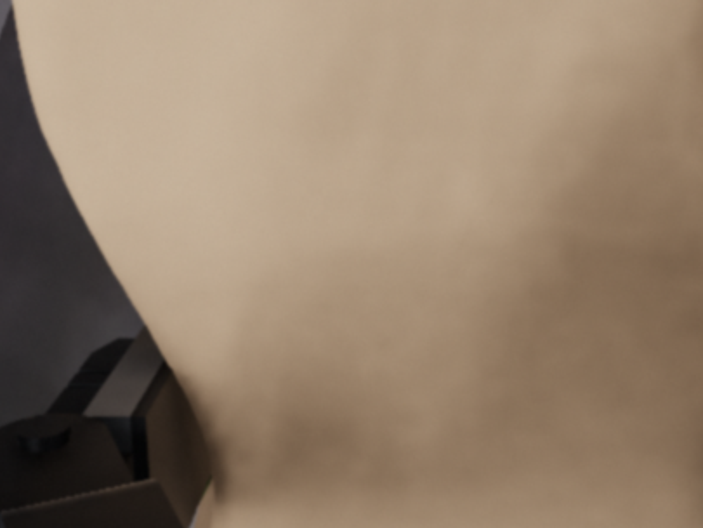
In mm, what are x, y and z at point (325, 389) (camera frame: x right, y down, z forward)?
(-3, 14, 130)

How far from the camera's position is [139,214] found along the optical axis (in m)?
0.118

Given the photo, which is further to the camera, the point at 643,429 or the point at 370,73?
the point at 643,429

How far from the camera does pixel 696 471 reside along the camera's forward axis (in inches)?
5.22

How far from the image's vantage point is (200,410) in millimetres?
134

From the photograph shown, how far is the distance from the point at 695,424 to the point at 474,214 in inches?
1.47

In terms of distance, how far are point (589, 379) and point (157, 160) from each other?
0.171 ft

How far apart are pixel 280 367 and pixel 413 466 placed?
21mm

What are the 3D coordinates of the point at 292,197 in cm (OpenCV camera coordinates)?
(-0.6, -0.7, 11.6)

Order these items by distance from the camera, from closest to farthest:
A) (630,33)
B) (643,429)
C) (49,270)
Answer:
(630,33) < (643,429) < (49,270)

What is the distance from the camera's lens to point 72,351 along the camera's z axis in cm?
55.8

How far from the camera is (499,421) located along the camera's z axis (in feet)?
0.429

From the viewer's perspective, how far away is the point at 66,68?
0.360ft

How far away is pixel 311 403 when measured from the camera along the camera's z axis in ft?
0.432

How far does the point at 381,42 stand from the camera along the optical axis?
106 millimetres

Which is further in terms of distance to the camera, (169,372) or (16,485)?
(169,372)

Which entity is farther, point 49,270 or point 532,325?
point 49,270

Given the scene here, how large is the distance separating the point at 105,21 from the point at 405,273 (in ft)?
0.128

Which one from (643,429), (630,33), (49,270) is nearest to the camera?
(630,33)

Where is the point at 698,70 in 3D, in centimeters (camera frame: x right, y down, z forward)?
(3.2, -1.8, 10.5)

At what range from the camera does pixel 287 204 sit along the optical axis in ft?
0.382

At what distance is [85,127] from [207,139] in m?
0.012

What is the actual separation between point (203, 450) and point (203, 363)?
2.4cm
